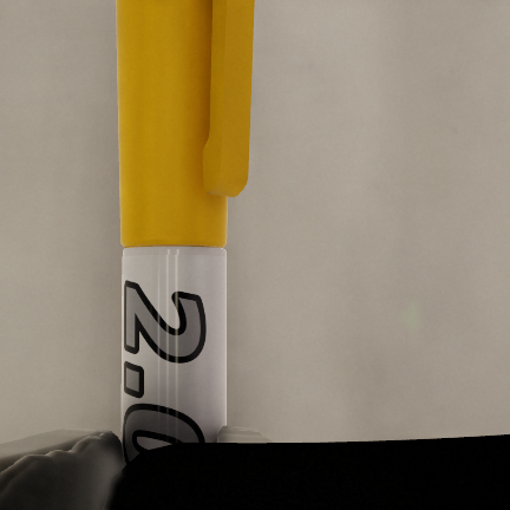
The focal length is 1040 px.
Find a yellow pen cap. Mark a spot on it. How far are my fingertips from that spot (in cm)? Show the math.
Where the fingertips would meet: at (168, 408), depth: about 9.8 cm
Yellow pen cap: at (203, 45), depth: about 9.9 cm
Ahead = object depth - fingertip depth = 9.9 - 9.8 = 0.1 cm
Right of the fingertips: about 0.3 cm
Down from the fingertips: about -3.5 cm
Total distance = sqrt(ahead^2 + right^2 + down^2) = sqrt(0.1^2 + 0.3^2 + (-3.5)^2) = 3.5 cm
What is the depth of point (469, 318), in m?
0.172
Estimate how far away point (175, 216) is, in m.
0.098
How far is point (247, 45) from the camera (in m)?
0.101
